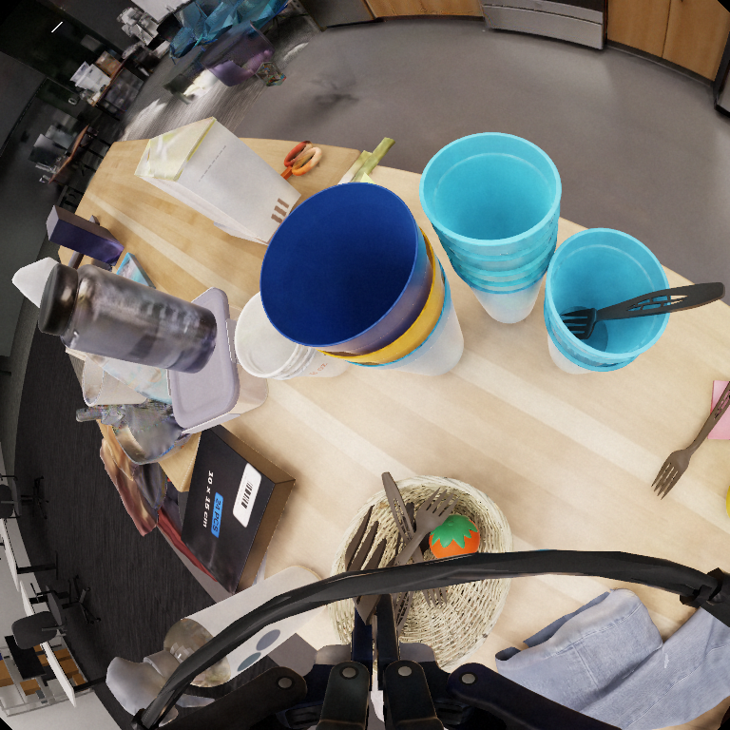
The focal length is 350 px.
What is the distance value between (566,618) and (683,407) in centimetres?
23.4

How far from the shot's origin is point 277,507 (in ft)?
1.171

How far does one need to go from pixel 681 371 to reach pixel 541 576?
0.239 metres

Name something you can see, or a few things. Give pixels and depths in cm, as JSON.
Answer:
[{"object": "black box", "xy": [247, 512], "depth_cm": 35.0}, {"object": "white box", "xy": [239, 201], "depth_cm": 34.5}, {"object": "dark plastic cutlery", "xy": [359, 558], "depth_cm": 9.5}, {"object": "blue cup", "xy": [460, 193], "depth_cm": 20.1}, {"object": "dark water bottle", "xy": [150, 333], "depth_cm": 30.3}, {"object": "fork", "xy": [695, 296], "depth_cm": 11.4}]

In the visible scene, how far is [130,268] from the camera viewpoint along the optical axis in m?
0.635

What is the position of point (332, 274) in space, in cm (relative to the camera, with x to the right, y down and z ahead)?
(-2.3, -6.3, 23.5)

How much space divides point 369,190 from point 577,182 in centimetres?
150.6

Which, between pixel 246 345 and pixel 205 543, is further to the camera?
pixel 205 543

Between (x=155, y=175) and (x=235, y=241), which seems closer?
(x=155, y=175)

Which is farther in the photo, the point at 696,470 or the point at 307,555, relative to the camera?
the point at 307,555

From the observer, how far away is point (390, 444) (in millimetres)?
352

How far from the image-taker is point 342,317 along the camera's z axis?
9.95 inches

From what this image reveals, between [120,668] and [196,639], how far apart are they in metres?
0.073

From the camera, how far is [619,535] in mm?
239

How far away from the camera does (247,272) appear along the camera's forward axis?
48.2cm

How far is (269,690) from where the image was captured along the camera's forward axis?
6.5 centimetres

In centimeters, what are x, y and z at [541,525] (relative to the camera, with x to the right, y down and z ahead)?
(16.5, 15.0, 27.5)

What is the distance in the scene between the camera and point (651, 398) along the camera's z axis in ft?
0.812
